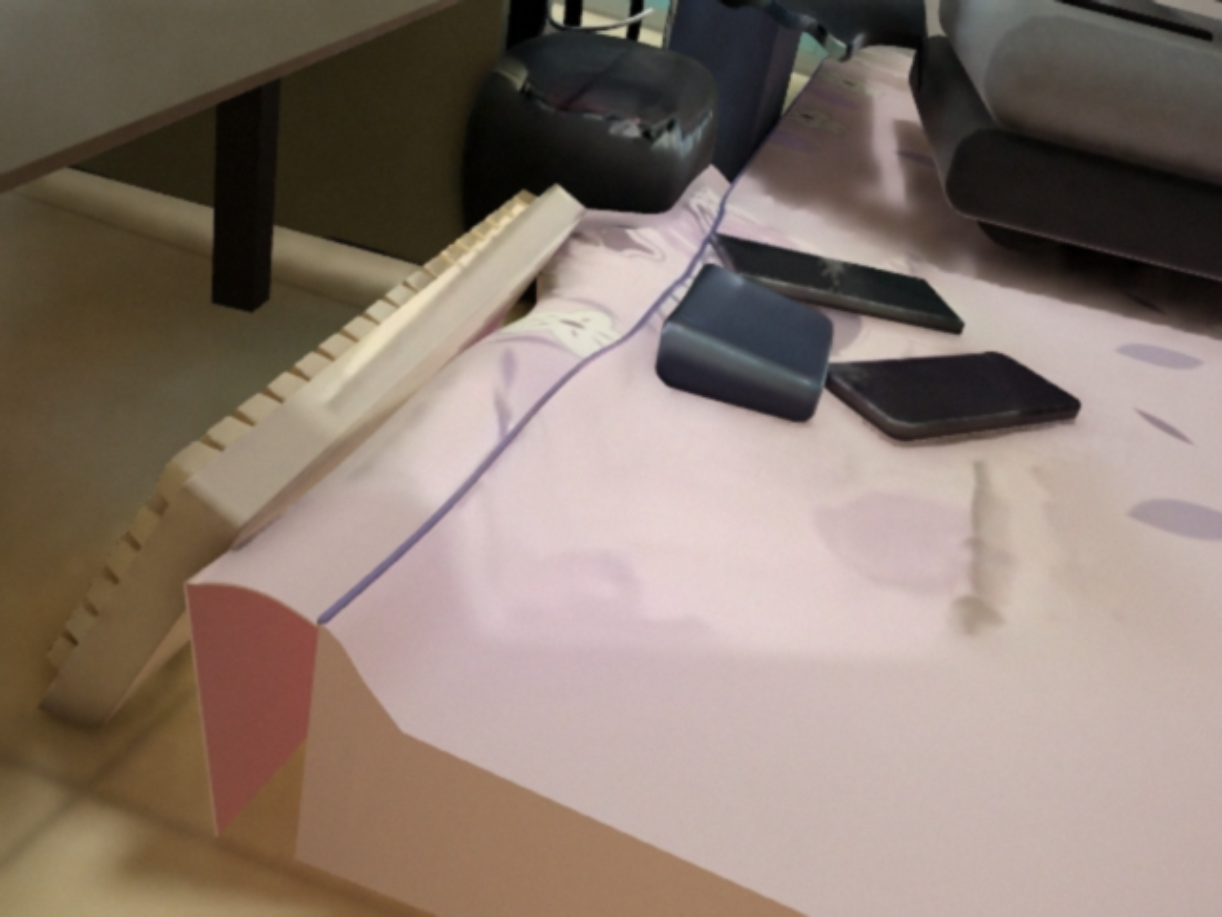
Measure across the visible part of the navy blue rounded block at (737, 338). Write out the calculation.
True span ≈ 9.2 cm
Edges: (666, 318), (828, 365)
Span in the image = sqrt((828 - 666)^2 + (365 - 318)^2) = 169 px
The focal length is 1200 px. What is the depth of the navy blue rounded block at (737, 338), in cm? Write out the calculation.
Distance = focal length * true span / span in the image = 1200 * 9.2 / 169 = 65.3 cm
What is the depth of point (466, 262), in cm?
53.8
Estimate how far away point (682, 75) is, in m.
0.85
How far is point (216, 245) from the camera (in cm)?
70.7
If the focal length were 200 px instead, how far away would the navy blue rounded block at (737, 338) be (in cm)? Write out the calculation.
Distance = focal length * true span / span in the image = 200 * 9.2 / 169 = 10.9 cm
